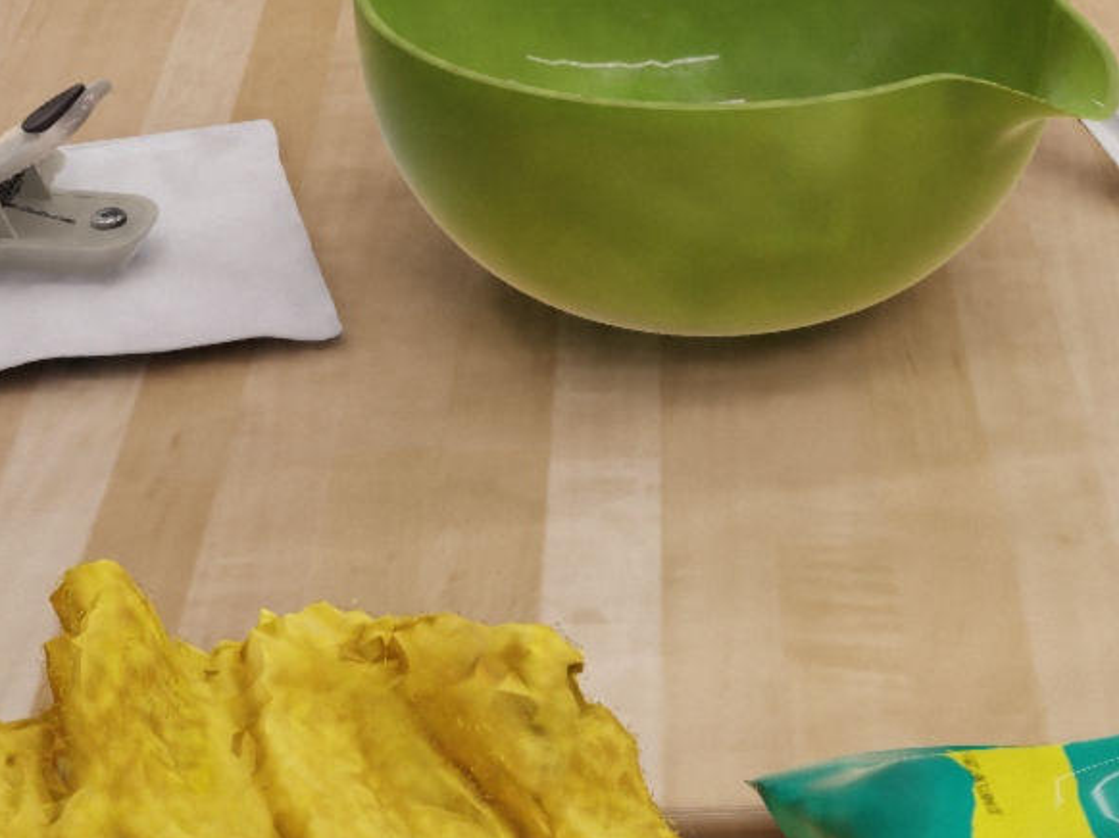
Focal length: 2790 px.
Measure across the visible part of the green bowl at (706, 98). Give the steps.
Real span ≈ 18.6 cm
Opposite edges: (375, 117), (1118, 63)
Apparent span = √((1118 - 375)² + (117 - 63)²) = 745 px
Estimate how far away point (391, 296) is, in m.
0.752
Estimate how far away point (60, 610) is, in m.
0.496
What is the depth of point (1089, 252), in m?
0.778
